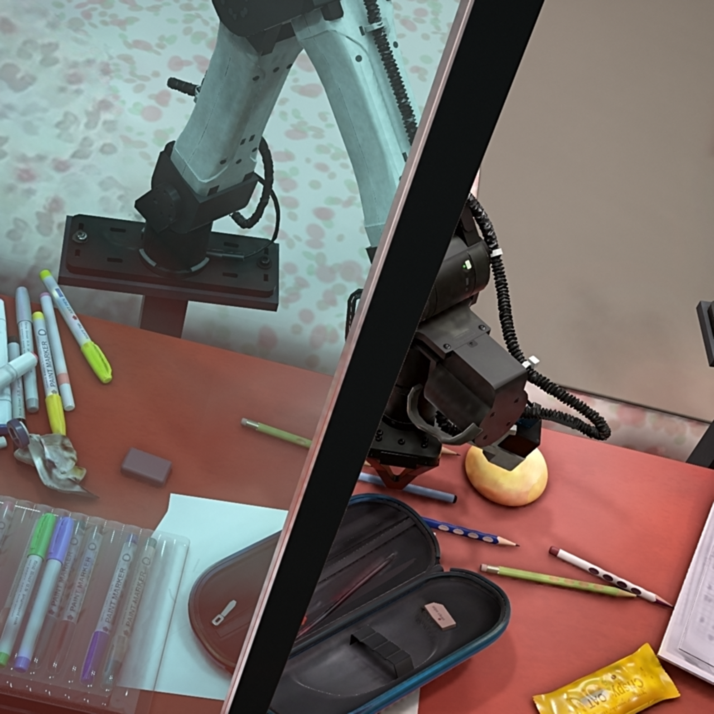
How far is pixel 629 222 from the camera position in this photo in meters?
2.114

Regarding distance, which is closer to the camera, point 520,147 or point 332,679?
point 332,679

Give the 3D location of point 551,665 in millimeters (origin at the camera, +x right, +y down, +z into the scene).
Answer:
(163, 259, 1251)

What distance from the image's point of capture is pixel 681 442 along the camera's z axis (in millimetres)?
1915

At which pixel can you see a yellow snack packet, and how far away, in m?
[620, 681], 1.240 m

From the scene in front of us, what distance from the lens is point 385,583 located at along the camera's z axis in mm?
1248

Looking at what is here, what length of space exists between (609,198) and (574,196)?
5.4 centimetres

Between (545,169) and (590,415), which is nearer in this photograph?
(590,415)

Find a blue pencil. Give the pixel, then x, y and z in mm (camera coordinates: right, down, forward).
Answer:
[458, 530], at (89, 153, 1311)

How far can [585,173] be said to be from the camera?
216.2 cm

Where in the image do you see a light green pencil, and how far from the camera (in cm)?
(519, 573), 129.5 cm

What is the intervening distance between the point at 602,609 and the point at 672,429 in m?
0.653

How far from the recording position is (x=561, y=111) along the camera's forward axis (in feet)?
7.347

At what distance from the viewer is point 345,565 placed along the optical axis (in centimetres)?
124.7

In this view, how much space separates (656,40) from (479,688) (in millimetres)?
1474

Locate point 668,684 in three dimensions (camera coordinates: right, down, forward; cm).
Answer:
(26.2, 27.6, 125.5)

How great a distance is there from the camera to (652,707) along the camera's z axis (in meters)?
1.248

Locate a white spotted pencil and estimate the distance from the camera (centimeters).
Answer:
(571, 558), 131.7 centimeters

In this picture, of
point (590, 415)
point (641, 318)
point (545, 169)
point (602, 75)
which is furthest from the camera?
point (602, 75)

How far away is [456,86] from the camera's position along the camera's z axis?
544 millimetres

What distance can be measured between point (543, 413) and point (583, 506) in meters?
0.190
